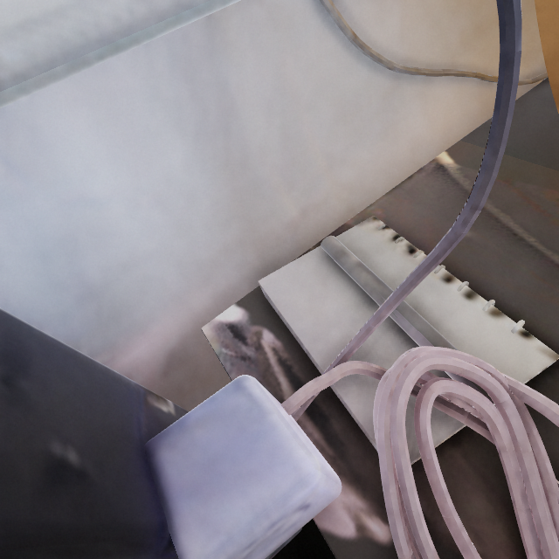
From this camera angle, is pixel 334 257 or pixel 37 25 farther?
pixel 334 257

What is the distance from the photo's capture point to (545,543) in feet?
0.253

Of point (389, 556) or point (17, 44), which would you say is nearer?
point (17, 44)

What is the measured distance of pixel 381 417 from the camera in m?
0.076

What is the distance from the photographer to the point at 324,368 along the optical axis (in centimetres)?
12.7

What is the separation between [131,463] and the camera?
0.215 feet

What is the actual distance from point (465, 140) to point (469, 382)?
17.9 cm

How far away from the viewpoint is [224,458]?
0.221ft

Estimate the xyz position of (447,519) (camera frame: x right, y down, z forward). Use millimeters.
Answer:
(40, 57, 74)

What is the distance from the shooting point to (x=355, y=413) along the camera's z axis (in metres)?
0.115

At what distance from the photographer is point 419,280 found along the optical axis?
0.261 ft

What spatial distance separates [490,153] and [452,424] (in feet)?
0.293

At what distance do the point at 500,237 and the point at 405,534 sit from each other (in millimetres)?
143

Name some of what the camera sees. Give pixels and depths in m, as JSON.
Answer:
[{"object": "pink coiled cable", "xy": [514, 454], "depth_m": 0.080}]

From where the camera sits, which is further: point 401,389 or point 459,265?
point 459,265

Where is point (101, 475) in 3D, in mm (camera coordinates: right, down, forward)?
(-32, 35, 55)

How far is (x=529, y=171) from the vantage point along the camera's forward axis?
179 mm

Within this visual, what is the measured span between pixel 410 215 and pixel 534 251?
0.062 m
